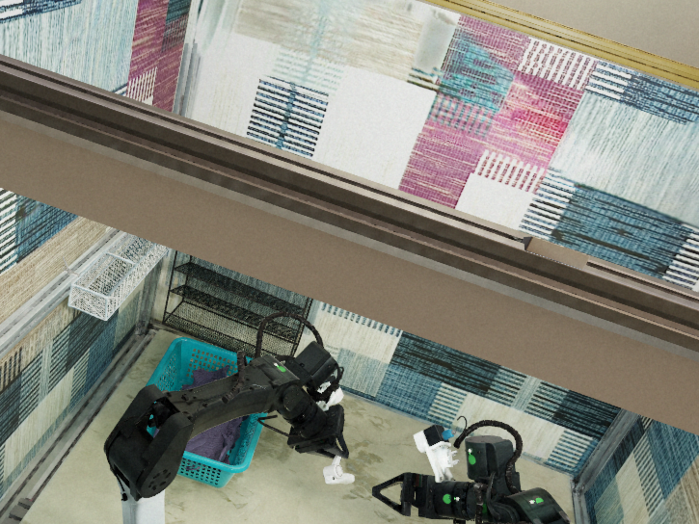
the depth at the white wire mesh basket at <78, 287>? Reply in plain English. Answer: That's 1.25 metres.
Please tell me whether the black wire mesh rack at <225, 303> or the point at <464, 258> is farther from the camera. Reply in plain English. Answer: The black wire mesh rack at <225, 303> is further.
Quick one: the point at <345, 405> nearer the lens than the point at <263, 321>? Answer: no
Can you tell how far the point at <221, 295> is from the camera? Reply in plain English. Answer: It's roughly 1.79 metres from the lens.
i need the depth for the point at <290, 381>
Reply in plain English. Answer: Roughly 1.11 metres from the viewpoint.
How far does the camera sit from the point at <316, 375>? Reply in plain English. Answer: Somewhere near 1.19 metres.
